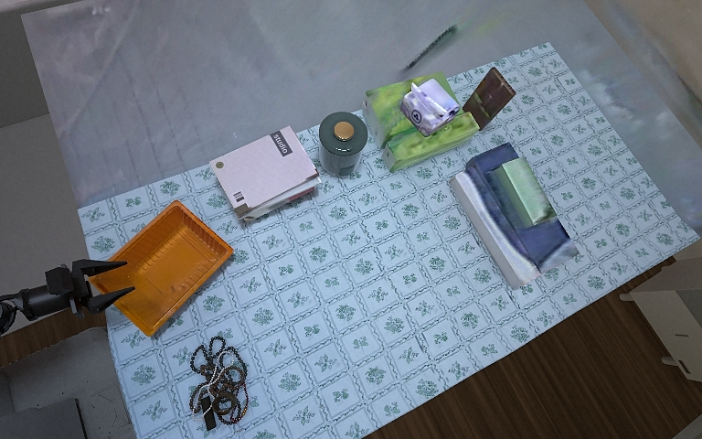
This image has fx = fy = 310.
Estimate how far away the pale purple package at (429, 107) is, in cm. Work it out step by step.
Real size ≈ 14.1 cm
Edges: (411, 88), (445, 125)
Apparent size = √((445 - 411)² + (125 - 88)²) = 50 px
Distance from the camera = focal length · real size / apparent size = 310 · 14.1 / 50 = 87.4 cm
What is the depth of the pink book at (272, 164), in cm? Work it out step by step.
Real size ≈ 23.2 cm
Edges: (224, 189), (303, 148)
Apparent size = √((303 - 224)² + (189 - 148)²) = 89 px
Distance from the camera = focal length · real size / apparent size = 310 · 23.2 / 89 = 80.8 cm
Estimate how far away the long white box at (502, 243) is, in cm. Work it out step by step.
Real size ≈ 35.8 cm
Edges: (460, 172), (526, 283)
Apparent size = √((526 - 460)² + (283 - 172)²) = 129 px
Distance from the camera = focal length · real size / apparent size = 310 · 35.8 / 129 = 86.0 cm
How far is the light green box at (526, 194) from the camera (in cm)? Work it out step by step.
Real size ≈ 19.1 cm
Edges: (509, 161), (541, 222)
Apparent size = √((541 - 509)² + (222 - 161)²) = 69 px
Distance from the camera = focal length · real size / apparent size = 310 · 19.1 / 69 = 85.8 cm
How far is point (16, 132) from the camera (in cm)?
134.2
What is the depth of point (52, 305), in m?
0.59
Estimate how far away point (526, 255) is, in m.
0.87
